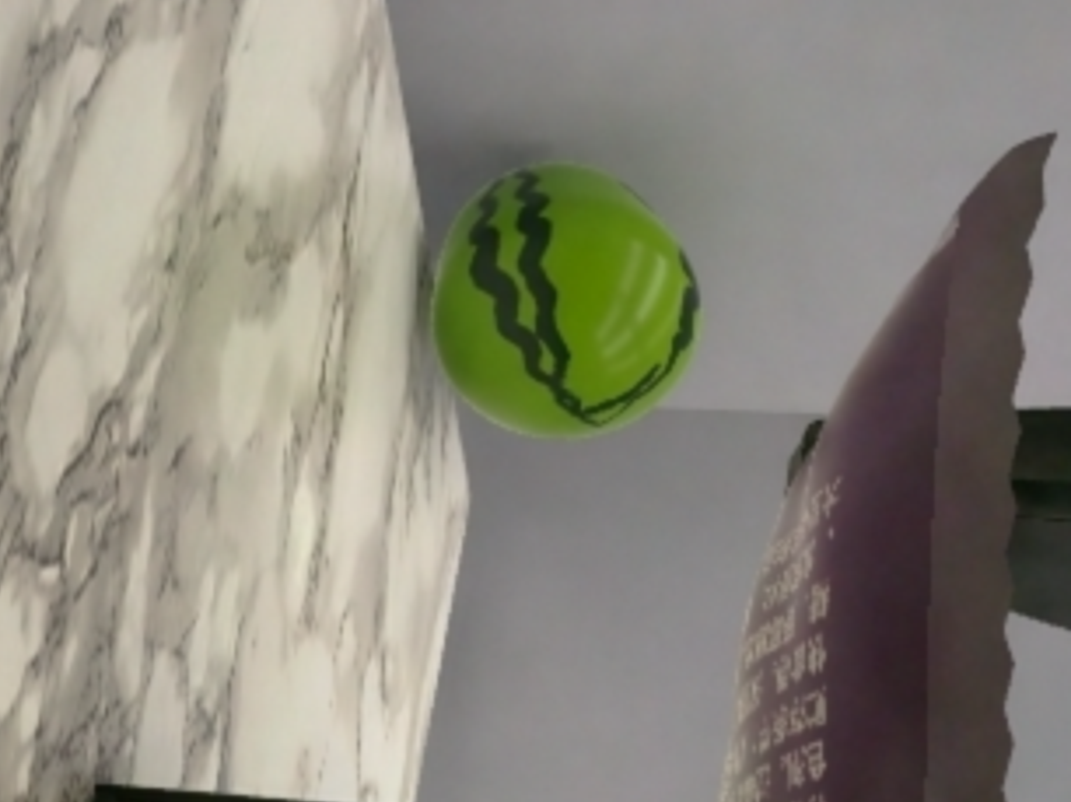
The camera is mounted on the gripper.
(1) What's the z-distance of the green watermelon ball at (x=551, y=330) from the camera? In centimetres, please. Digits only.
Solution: 76
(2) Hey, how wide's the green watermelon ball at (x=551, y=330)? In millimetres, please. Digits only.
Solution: 82
